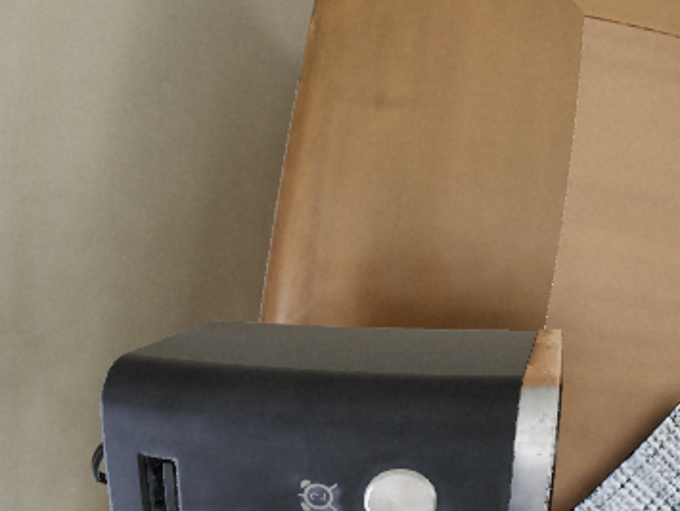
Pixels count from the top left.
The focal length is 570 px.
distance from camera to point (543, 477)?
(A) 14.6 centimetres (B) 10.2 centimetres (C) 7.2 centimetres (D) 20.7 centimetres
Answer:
(C) 7.2 centimetres
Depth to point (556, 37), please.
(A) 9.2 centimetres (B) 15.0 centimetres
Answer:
(B) 15.0 centimetres
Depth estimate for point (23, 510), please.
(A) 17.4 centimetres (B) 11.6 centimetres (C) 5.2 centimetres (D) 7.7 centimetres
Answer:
(A) 17.4 centimetres
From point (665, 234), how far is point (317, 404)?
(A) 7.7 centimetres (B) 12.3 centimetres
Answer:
(B) 12.3 centimetres
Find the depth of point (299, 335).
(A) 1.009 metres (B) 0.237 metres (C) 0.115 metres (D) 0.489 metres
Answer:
(C) 0.115 metres
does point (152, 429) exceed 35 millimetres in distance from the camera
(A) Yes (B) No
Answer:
(A) Yes
